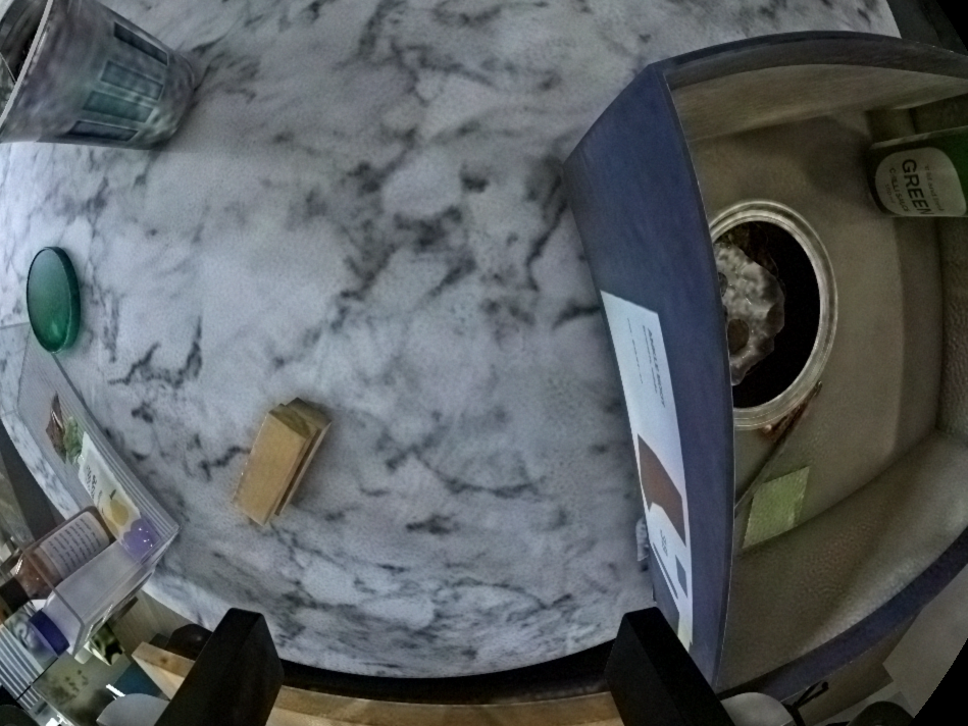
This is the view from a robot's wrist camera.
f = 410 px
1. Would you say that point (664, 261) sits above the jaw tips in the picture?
yes
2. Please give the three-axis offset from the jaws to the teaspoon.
20.9 centimeters to the right, 0.2 centimeters up, 10.8 centimeters forward
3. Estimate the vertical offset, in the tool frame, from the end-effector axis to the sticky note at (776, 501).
5.4 centimeters down
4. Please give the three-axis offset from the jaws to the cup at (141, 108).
16.6 centimeters to the left, 17.9 centimeters up, 10.4 centimeters forward
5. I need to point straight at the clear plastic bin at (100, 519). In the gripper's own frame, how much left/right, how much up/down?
24.6 centimeters to the left, 7.8 centimeters down
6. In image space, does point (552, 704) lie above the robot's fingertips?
no
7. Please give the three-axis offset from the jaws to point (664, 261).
5.4 centimeters to the right, 7.9 centimeters up, 2.7 centimeters forward
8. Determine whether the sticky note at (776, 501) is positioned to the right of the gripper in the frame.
yes
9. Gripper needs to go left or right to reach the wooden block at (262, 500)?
left
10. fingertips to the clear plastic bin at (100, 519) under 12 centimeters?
no
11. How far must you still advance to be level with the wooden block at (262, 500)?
12.9 centimeters
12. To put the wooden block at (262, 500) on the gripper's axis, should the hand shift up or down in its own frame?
down
